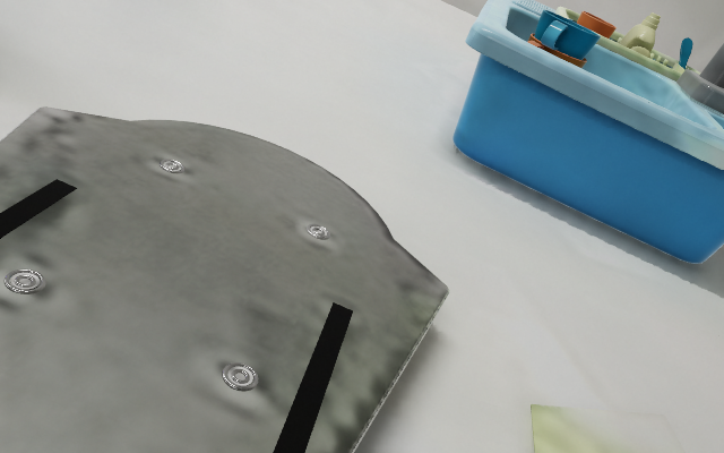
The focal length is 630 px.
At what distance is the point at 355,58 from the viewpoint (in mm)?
623

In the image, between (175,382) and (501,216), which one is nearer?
(175,382)

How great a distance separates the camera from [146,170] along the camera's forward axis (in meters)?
0.261

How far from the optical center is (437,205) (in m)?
0.400

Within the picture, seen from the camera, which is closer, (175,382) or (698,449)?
(175,382)

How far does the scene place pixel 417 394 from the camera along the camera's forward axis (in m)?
0.243

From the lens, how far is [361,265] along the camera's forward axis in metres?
0.264

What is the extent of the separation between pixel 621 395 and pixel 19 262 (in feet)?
0.850

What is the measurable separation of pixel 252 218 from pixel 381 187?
5.60 inches

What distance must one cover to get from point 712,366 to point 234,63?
37.6cm

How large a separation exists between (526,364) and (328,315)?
0.112m

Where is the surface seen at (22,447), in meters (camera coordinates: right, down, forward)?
(-0.077, 0.050, 0.143)

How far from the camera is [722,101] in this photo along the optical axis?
53.8 cm

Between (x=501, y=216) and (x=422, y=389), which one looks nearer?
(x=422, y=389)

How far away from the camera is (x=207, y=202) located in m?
0.259

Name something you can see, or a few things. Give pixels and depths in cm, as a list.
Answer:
- blue cup (551, 33): 55.1 cm

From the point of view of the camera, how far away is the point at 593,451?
0.251 m

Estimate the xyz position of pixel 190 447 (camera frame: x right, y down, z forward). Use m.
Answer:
(-0.043, 0.056, 0.160)
